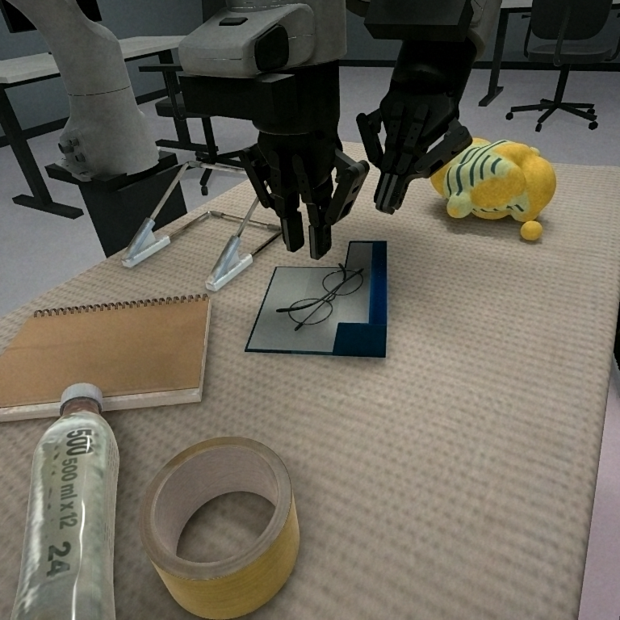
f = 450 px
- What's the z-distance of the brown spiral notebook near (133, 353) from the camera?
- Estimated at 43.6 cm.
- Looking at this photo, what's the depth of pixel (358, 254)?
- About 53.8 cm from the camera.
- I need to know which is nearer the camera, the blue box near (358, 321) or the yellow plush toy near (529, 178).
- It looks like the blue box is nearer.
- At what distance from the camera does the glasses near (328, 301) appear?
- The camera is 49.4 cm from the glasses near (328, 301).
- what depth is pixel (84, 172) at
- The depth is 85.6 cm.
